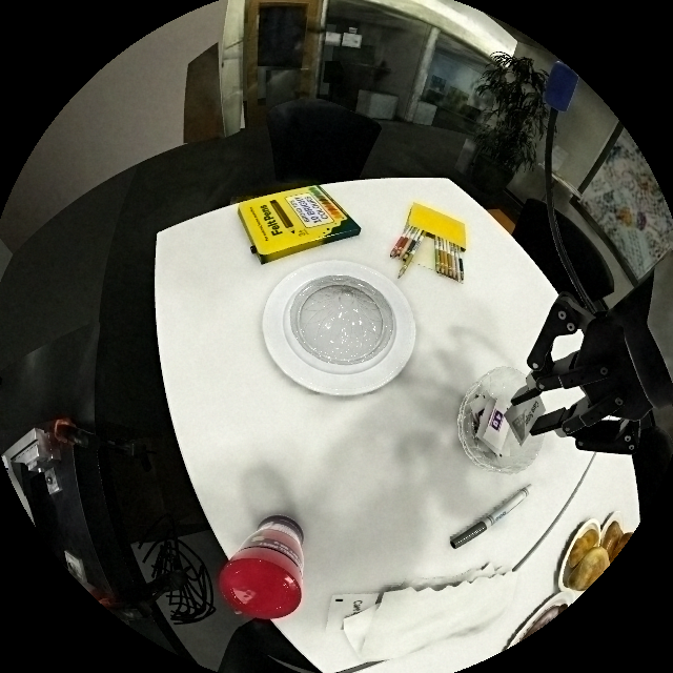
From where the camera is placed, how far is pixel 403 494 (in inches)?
8.60

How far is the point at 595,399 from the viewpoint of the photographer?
0.096 meters

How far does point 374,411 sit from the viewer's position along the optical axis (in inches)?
10.19

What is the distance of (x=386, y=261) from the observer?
363 millimetres

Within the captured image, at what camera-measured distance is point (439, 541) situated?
19.2cm

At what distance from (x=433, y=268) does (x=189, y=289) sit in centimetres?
37.6

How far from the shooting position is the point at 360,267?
1.098 ft

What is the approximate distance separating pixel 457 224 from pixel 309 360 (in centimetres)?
41.1

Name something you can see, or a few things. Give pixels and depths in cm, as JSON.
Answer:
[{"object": "clear round glassware", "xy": [348, 329], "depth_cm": 26.6}, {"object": "small flat rectangle", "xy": [525, 420], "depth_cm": 16.7}, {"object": "white paper", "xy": [421, 594], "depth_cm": 14.8}]

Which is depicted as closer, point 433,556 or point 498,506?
point 433,556

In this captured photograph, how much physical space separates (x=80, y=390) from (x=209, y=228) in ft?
1.125

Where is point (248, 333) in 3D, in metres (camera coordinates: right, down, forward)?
(-0.107, -0.003, 0.285)

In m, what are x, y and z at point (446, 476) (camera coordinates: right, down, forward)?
(0.125, 0.160, 0.229)

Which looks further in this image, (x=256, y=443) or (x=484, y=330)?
(x=484, y=330)

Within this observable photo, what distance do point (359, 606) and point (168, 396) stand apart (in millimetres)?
326

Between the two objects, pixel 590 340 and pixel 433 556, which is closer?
pixel 590 340

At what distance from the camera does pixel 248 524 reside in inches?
7.44

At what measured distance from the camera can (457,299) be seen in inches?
13.62
